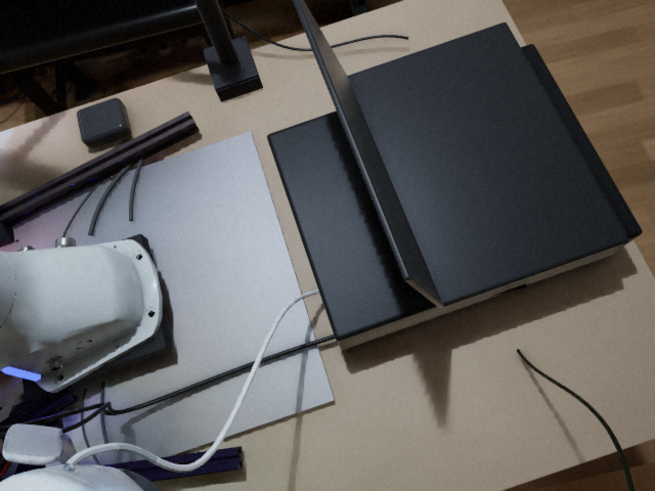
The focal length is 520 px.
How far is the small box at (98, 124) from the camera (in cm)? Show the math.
True size ≈ 7.4 cm
Edges: (80, 131), (127, 115)
Size in pixels = √((127 − 80)² + (131 − 115)²) = 50 px
Depth = focal length × true size / size in pixels = 520 × 7.4 / 50 = 77.0 cm
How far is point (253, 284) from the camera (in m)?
0.713
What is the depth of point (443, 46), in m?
0.691
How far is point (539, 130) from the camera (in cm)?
64.1
